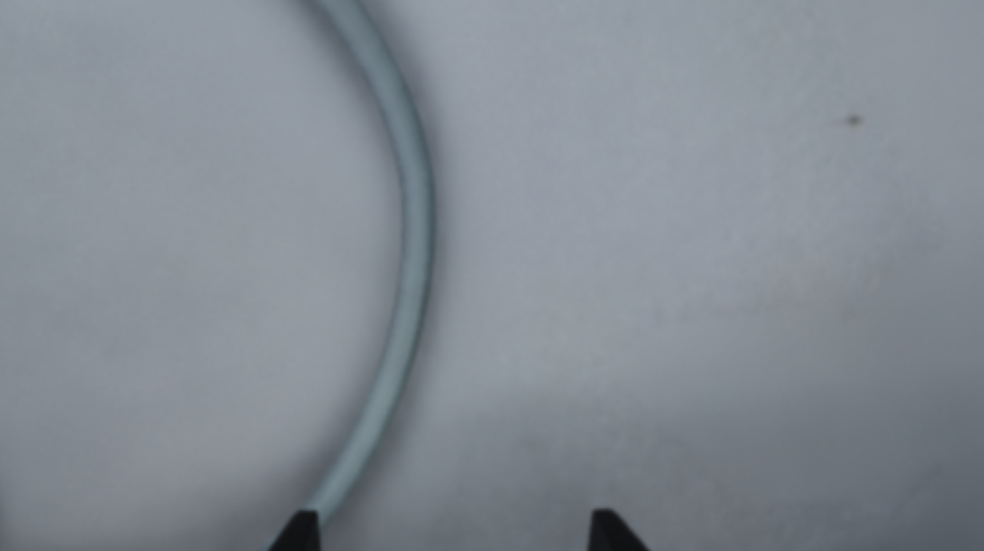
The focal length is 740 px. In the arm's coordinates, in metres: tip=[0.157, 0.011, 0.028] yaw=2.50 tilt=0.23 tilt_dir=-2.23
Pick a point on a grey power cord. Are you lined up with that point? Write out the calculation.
Grey power cord: at (422, 225)
Spot straight below the gripper: (445, 392)
Gap right in the picture ≈ -0.004 m
Gap up in the picture ≈ 0.039 m
Picture right, in the arm's axes = (cos(yaw), sin(yaw)) = (cos(2.50), sin(2.50)) = (-0.801, 0.598)
Picture up, in the arm's axes = (-sin(yaw), cos(yaw)) = (-0.598, -0.801)
Move = gap right · picture right + gap up · picture up = -0.004 · (-0.801, 0.598) + 0.039 · (-0.598, -0.801) = (-0.020, -0.034) m
Target = tip + move = (0.157, 0.011) + (-0.020, -0.034) = (0.137, -0.023) m
Length of the move = √((-0.020)² + (-0.034)²) = 0.039 m
Lined up (within 0.02 m)? 0.039 ≥ 0.02, so no
